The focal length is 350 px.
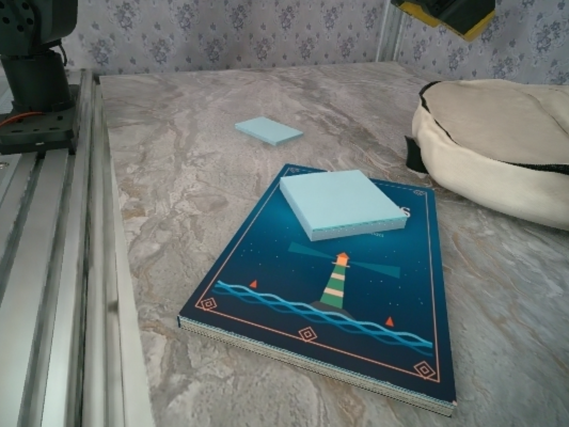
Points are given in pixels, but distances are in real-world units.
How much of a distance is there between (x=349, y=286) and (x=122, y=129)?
0.359m

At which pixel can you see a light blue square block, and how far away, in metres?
(309, 198), 0.274 metres

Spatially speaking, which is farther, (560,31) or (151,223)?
(560,31)

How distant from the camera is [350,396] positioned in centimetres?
16.6

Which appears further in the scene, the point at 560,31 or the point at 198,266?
the point at 560,31

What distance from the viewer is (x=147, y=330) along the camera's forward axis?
187mm

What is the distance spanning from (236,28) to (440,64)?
0.473 metres

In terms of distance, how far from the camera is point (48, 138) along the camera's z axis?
360 mm

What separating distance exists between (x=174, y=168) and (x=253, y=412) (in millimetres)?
256

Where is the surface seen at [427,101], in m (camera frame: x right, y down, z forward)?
(0.169, -0.132, 0.423)

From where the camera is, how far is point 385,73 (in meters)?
0.785

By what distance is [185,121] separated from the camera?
1.530 ft

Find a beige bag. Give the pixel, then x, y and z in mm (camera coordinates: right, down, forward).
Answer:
(475, 132), at (196, -83, 371)

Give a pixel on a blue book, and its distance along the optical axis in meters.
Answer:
[278, 305], 0.195 meters

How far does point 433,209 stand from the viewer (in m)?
0.291

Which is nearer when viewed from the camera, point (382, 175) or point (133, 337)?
point (133, 337)

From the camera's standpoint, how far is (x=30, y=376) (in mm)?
169

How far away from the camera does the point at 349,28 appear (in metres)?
0.873

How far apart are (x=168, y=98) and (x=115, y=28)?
0.261 m

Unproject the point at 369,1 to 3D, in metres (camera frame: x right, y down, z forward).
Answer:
(0.206, -0.514, 0.859)
